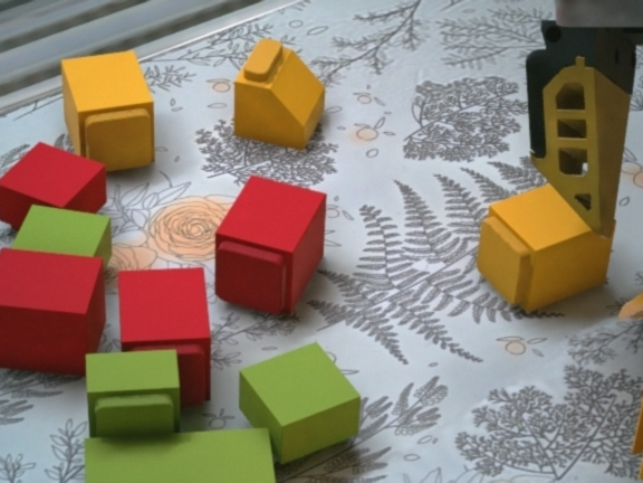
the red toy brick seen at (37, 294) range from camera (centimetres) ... 66.4
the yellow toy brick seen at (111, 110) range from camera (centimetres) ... 75.4
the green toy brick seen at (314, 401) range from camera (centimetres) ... 63.8
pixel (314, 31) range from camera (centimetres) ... 86.0
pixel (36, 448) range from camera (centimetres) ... 64.9
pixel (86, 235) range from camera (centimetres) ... 70.2
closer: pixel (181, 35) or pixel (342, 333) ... pixel (342, 333)
